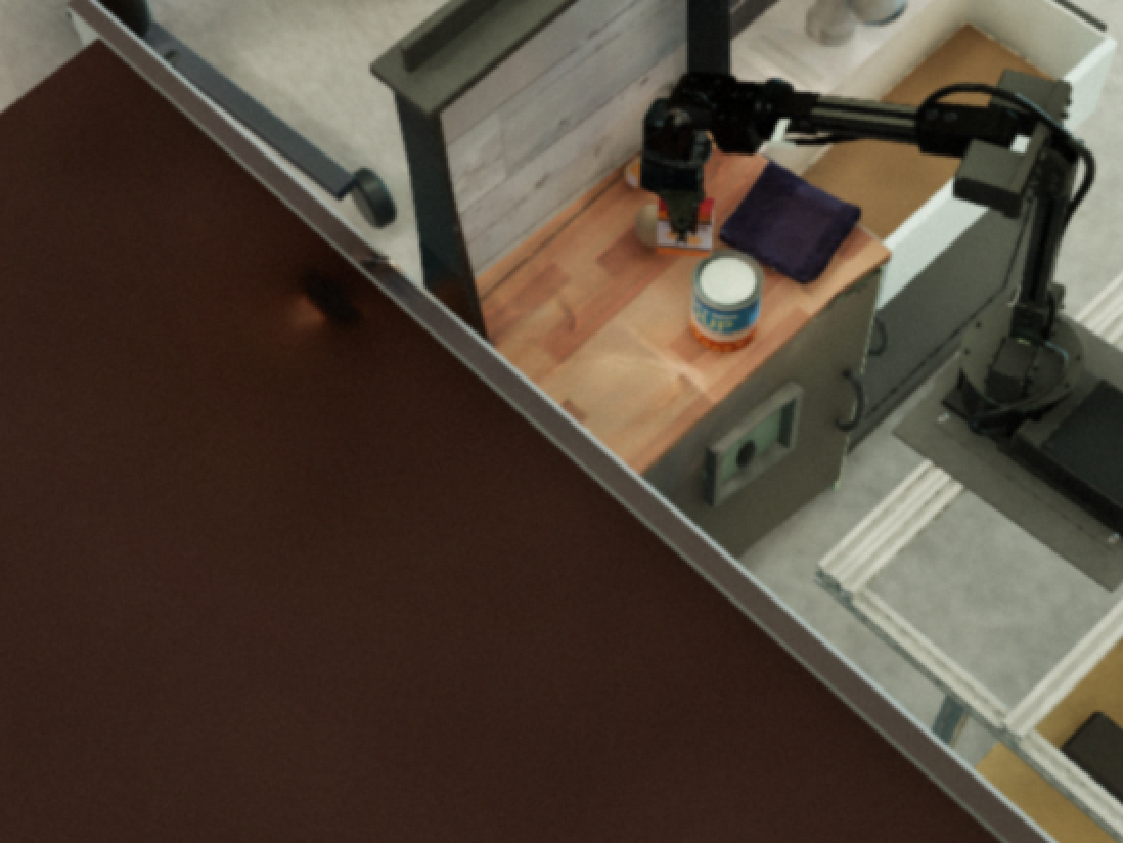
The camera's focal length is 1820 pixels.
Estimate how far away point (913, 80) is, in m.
1.967
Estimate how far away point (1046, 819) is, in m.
1.844
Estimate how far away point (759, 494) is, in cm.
203.5
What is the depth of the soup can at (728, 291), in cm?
176.6
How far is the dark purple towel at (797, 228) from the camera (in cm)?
180.3
